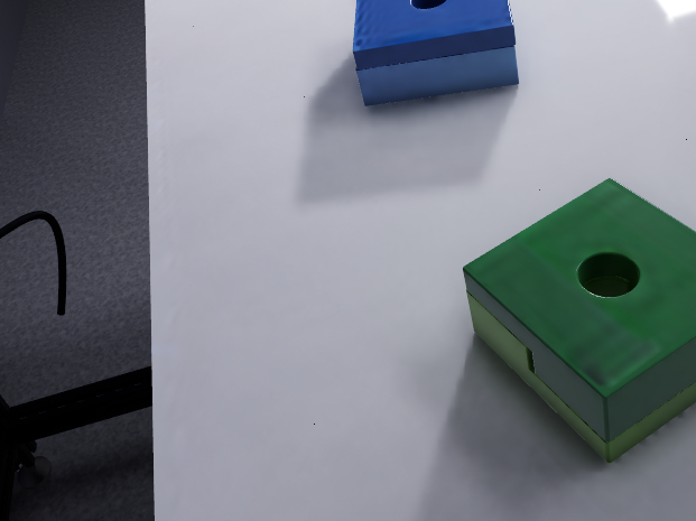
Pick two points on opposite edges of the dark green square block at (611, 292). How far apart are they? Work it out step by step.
True size ~ 6.4 cm
Endpoints: (553, 210), (681, 391)
Size in pixels = sqrt((681 - 553)**2 + (391 - 210)**2) = 222 px
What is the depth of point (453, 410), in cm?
26.0
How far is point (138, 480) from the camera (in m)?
1.445
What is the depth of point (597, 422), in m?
0.227
